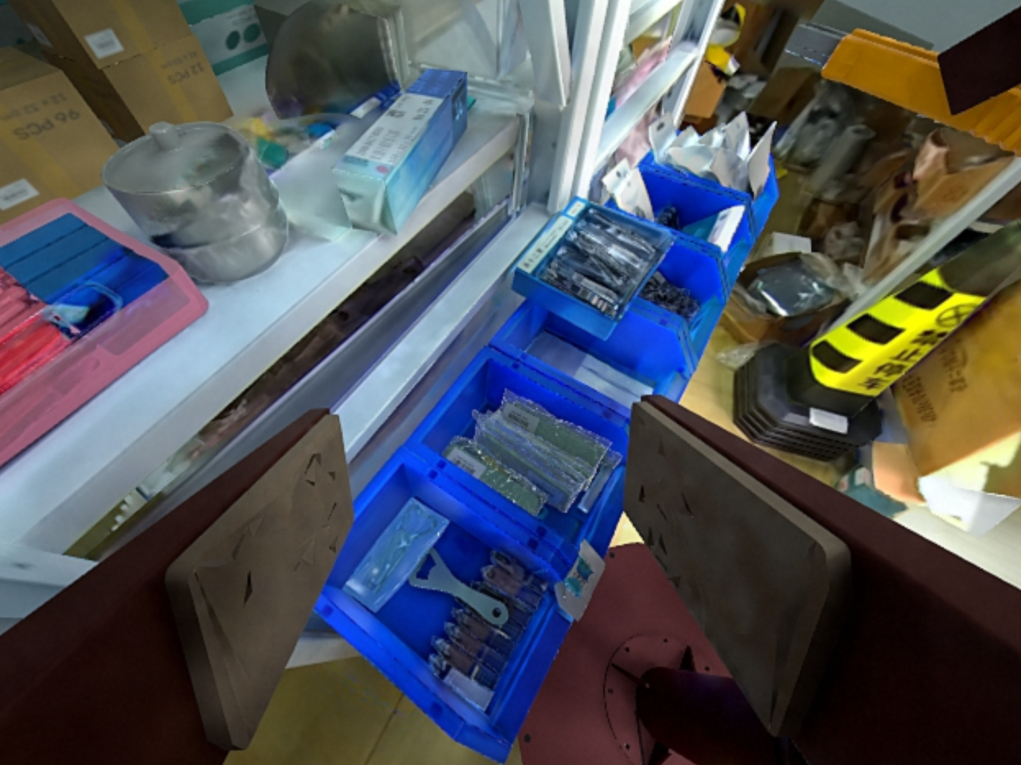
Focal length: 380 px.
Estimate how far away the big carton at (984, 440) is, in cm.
86.3
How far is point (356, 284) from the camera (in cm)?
26.8
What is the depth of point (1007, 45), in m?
0.135
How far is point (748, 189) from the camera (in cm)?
48.3
